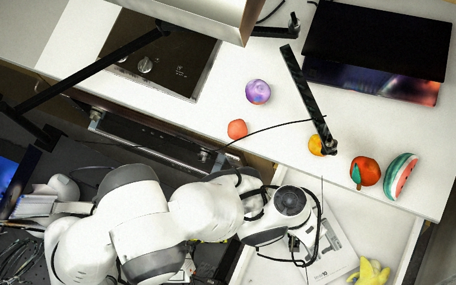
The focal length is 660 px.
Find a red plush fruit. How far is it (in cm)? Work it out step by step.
Location: (361, 174)
Edges: (358, 156), (370, 185)
Size in the image = sqrt((370 - 358)^2 + (185 - 156)^2) = 31 px
Actual size ≈ 7.6 cm
Depth = focal length * actual size / size in the image = 660 * 7.6 / 31 = 161.8 cm
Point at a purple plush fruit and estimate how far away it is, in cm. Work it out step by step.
Location: (261, 91)
Edges: (257, 79), (257, 105)
Size in the image = 105 - 79 = 26 px
Actual size ≈ 6.6 cm
Depth = focal length * actual size / size in the image = 660 * 6.6 / 26 = 167.5 cm
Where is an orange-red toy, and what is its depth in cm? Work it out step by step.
Location: (240, 128)
Edges: (227, 133), (246, 125)
Size in the image = sqrt((246 - 227)^2 + (133 - 125)^2) = 21 px
Actual size ≈ 5.2 cm
Depth = focal length * actual size / size in the image = 660 * 5.2 / 21 = 163.4 cm
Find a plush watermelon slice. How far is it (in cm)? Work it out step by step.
Location: (391, 176)
Edges: (385, 195), (408, 152)
Size in the image = sqrt((408 - 385)^2 + (195 - 152)^2) = 49 px
Actual size ≈ 11.9 cm
Depth = focal length * actual size / size in the image = 660 * 11.9 / 49 = 160.3 cm
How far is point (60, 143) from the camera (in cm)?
191.4
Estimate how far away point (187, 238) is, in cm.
116.2
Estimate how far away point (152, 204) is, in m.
1.13
